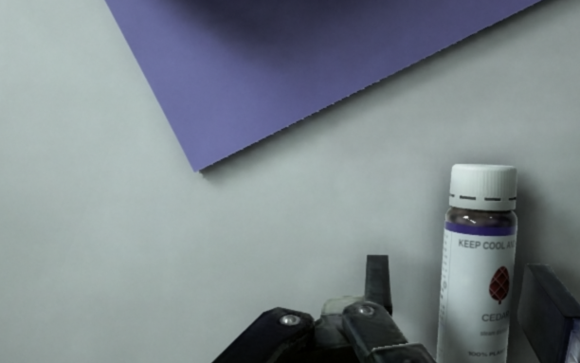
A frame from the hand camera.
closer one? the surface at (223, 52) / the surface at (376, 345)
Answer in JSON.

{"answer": "surface at (376, 345)"}

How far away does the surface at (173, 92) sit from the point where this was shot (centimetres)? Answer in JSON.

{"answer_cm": 18.2}

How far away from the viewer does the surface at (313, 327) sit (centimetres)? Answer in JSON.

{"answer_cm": 11.5}

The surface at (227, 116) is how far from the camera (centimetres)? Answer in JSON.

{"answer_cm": 17.9}

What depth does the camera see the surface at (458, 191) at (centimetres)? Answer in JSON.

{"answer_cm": 15.4}

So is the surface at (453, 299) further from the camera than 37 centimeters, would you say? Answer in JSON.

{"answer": false}

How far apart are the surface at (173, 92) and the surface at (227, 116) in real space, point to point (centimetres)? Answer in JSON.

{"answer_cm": 2.0}

